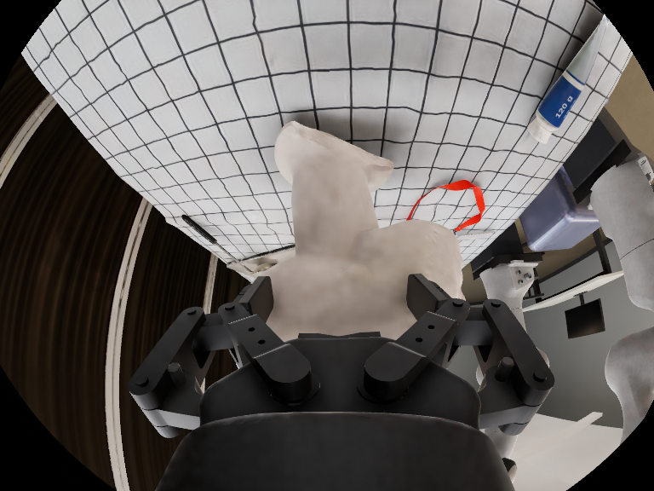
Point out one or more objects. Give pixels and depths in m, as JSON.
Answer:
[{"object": "silver ladle", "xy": [203, 232], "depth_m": 0.448}, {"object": "red lanyard", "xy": [473, 220], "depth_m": 0.424}]

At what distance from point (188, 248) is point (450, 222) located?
3.011ft

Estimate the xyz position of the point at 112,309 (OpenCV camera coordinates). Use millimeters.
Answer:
(-604, 179, 503)

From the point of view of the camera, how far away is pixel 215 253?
60.6cm

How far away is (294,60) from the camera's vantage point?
181 millimetres

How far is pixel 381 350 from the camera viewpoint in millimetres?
65

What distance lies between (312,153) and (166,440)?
1006mm

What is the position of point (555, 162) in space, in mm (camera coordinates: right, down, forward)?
(356, -129, 256)

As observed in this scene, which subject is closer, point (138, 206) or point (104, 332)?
point (104, 332)

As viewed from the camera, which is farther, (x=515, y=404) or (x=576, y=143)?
(x=576, y=143)

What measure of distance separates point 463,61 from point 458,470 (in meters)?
0.273

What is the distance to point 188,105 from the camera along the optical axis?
8.34 inches

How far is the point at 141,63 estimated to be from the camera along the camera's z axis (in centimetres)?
15.0

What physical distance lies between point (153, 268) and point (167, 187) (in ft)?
1.700

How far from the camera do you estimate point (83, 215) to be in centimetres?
43.8

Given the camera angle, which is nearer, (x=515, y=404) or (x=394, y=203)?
(x=515, y=404)

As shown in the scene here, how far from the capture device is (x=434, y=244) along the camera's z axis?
0.174 m

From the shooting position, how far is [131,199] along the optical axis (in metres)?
0.611
